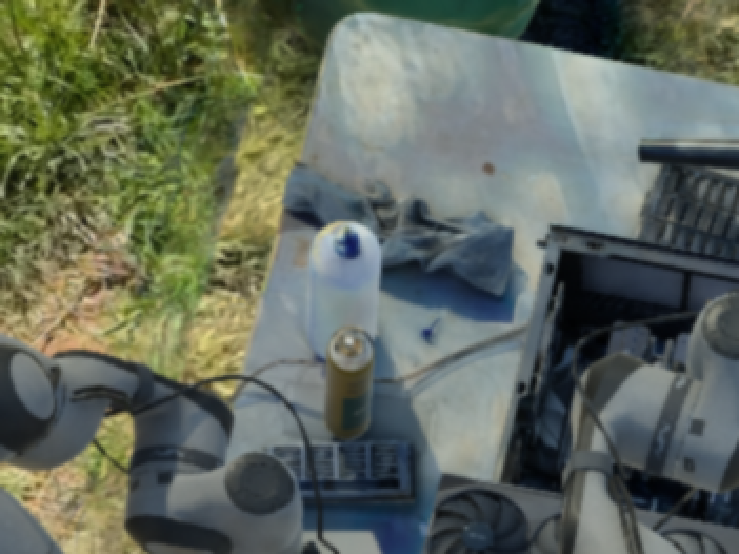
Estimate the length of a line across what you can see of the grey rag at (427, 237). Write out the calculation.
Actual size ≈ 27.3 cm
Edge pixels: (282, 196), (511, 261)
Size in the image = √((511 - 282)² + (261 - 196)²) = 238 px
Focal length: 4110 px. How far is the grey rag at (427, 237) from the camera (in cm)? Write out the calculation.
Distance from the camera = focal length · actual size / size in the image = 4110 · 27.3 / 238 = 471.4 cm
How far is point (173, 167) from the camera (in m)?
5.485
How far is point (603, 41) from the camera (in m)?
5.603
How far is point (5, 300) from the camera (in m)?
5.427
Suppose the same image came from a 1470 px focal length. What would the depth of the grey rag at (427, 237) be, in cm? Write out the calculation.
Distance from the camera = focal length · actual size / size in the image = 1470 · 27.3 / 238 = 168.6 cm
